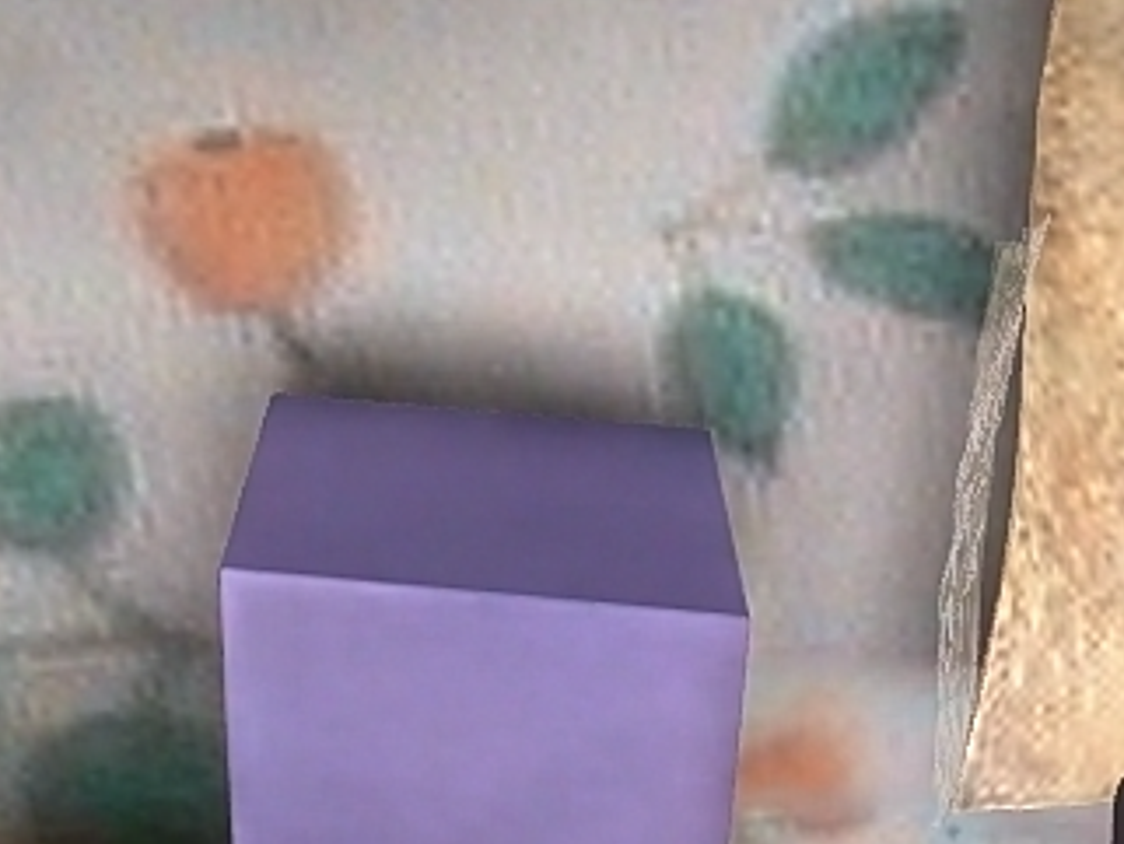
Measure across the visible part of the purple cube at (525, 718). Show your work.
Real size ≈ 5.2 cm
Opposite edges: (224, 691), (738, 738)
Size in pixels = √((738 - 224)² + (738 - 691)²) = 516 px
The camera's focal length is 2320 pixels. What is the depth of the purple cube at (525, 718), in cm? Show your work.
Distance = focal length · real size / size in pixels = 2320 · 5.2 / 516 = 23.4 cm
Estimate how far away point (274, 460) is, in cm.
25.6
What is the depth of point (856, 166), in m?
0.27
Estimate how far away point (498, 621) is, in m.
0.23
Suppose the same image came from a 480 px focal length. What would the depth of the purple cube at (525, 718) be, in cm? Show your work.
Distance = focal length · real size / size in pixels = 480 · 5.2 / 516 = 4.8 cm
